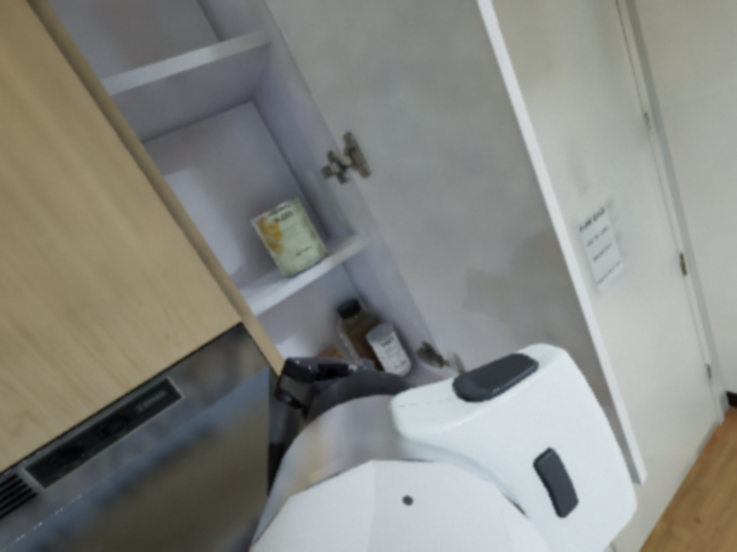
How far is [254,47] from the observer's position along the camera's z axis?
19.05 inches

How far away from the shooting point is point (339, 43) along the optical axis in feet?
1.266

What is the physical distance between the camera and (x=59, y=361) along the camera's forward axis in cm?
35.5

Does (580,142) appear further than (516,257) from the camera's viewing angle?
Yes

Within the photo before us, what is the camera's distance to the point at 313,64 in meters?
0.432

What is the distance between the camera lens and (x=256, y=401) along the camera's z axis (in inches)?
16.03

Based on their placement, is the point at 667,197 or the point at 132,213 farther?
the point at 667,197

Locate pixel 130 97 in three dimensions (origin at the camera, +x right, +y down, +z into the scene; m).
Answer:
(-0.301, -0.226, 0.446)

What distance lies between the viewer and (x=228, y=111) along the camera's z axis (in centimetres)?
66.9

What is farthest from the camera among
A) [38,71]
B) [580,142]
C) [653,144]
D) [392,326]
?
[653,144]

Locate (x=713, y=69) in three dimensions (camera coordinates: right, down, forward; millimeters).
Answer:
(1171, -699, 1179)

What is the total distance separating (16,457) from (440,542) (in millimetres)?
468

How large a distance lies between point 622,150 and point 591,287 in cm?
50.5

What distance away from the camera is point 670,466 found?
1.529 m

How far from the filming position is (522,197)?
1.076 feet

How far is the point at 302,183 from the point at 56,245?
0.429 metres

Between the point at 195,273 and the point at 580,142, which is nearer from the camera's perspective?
the point at 195,273

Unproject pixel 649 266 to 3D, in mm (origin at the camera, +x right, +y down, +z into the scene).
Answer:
(1105, -37, 1367)

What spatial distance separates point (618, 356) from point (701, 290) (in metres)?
0.673

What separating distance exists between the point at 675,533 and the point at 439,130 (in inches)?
80.37

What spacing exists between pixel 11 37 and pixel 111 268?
22.5 cm

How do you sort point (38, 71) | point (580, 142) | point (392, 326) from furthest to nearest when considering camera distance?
point (580, 142), point (392, 326), point (38, 71)

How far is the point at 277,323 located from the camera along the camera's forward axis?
28.79 inches
